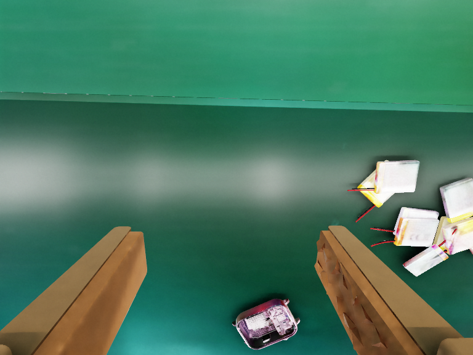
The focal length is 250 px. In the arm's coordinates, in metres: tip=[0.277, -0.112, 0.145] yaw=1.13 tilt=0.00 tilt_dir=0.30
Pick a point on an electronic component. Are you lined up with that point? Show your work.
Electronic component: at (267, 328)
Going straight down, the gripper lands at: (230, 157)
Error right in the picture ≈ 0.032 m
Error up in the picture ≈ -0.144 m
Picture right, in the arm's axes = (cos(yaw), sin(yaw)) = (cos(1.13), sin(1.13)) = (0.427, 0.904)
Picture up, in the arm's axes = (-sin(yaw), cos(yaw)) = (-0.904, 0.427)
Move = error right * picture right + error up * picture up = 0.032 * (0.427, 0.904) + (-0.144) * (-0.904, 0.427) = (0.144, -0.033) m
New position = tip + move = (0.277, -0.112) + (0.144, -0.033) = (0.421, -0.145) m
Distance to move = sqrt(0.144^2 + (-0.033)^2) = 0.148 m
Lined up (within 0.02 m)? 0.148 >= 0.02, so no
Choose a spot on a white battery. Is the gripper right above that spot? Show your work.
White battery: at (420, 267)
Going straight down, the gripper lands at: (230, 157)
Error right in the picture ≈ 0.144 m
Error up in the picture ≈ -0.080 m
Picture right, in the arm's axes = (cos(yaw), sin(yaw)) = (cos(1.13), sin(1.13)) = (0.427, 0.904)
Picture up, in the arm's axes = (-sin(yaw), cos(yaw)) = (-0.904, 0.427)
Move = error right * picture right + error up * picture up = 0.144 * (0.427, 0.904) + (-0.080) * (-0.904, 0.427) = (0.134, 0.096) m
New position = tip + move = (0.277, -0.112) + (0.134, 0.096) = (0.411, -0.016) m
Distance to move = sqrt(0.134^2 + 0.096^2) = 0.165 m
Lined up (within 0.02 m)? 0.165 >= 0.02, so no
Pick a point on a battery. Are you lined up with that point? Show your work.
Battery: at (379, 197)
Going straight down, the gripper lands at: (230, 157)
Error right in the picture ≈ 0.105 m
Error up in the picture ≈ -0.026 m
Picture right, in the arm's axes = (cos(yaw), sin(yaw)) = (cos(1.13), sin(1.13)) = (0.427, 0.904)
Picture up, in the arm's axes = (-sin(yaw), cos(yaw)) = (-0.904, 0.427)
Move = error right * picture right + error up * picture up = 0.105 * (0.427, 0.904) + (-0.026) * (-0.904, 0.427) = (0.068, 0.084) m
New position = tip + move = (0.277, -0.112) + (0.068, 0.084) = (0.345, -0.028) m
Distance to move = sqrt(0.068^2 + 0.084^2) = 0.108 m
Lined up (within 0.02 m)? 0.108 >= 0.02, so no
